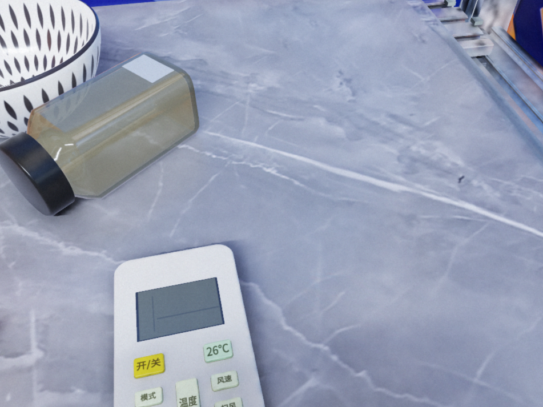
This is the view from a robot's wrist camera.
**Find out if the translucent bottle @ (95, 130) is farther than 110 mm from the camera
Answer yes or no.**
yes

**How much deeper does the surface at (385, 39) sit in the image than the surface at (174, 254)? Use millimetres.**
163

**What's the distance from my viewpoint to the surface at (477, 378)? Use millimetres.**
192

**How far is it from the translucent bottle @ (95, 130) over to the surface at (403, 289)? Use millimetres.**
167

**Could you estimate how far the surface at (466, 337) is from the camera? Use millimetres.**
203

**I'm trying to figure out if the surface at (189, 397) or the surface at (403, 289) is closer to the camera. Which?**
surface at (189, 397)

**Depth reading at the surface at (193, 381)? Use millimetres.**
171

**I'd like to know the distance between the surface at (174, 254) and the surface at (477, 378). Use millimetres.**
138

